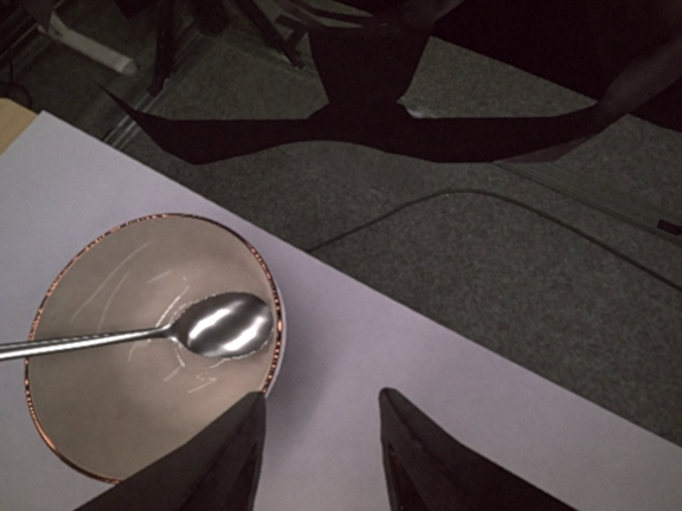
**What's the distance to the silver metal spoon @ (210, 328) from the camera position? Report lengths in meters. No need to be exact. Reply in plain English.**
From where the picture was taken, the silver metal spoon @ (210, 328) is about 0.16 meters away.

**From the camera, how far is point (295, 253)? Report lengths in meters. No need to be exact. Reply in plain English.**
From the lens, point (295, 253) is about 0.20 meters away.

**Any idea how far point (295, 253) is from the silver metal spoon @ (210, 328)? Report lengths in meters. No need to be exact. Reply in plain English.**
The straight-line distance between point (295, 253) and the silver metal spoon @ (210, 328) is 0.07 meters.

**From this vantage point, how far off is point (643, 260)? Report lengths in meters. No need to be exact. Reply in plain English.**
The scene depth at point (643, 260) is 0.89 meters.

